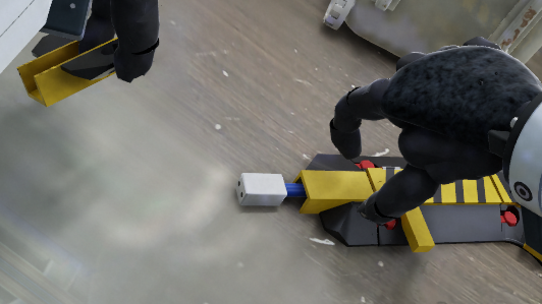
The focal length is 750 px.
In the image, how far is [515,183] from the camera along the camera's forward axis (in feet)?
1.333

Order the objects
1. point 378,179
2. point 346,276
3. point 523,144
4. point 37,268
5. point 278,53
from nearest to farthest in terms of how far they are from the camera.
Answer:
point 523,144, point 37,268, point 346,276, point 378,179, point 278,53

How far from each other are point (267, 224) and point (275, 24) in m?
0.233

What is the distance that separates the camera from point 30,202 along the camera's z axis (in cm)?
49.8

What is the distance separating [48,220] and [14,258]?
0.036 metres

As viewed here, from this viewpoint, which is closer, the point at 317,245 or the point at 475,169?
the point at 475,169

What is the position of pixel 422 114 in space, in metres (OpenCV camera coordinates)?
(0.094, -0.023, 0.464)

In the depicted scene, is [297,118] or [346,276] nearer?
[346,276]

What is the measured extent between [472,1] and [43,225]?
1.375 ft

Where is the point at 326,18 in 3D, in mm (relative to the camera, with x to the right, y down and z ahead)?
(54, -129, 723)

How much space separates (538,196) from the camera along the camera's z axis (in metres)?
0.396

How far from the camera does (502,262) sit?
2.079ft

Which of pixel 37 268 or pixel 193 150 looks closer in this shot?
pixel 37 268

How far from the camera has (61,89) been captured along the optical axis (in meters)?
0.464

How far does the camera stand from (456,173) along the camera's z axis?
1.519ft

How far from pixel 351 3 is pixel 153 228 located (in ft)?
1.014

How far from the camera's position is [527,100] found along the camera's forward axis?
433 mm

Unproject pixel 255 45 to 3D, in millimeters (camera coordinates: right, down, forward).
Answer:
(-14, -98, 685)

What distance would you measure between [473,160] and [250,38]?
0.972 ft

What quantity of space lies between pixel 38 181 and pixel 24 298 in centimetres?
8.7

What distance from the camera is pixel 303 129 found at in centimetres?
64.1

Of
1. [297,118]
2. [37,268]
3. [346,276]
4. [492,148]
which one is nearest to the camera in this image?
[492,148]

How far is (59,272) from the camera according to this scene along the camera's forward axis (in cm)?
47.6
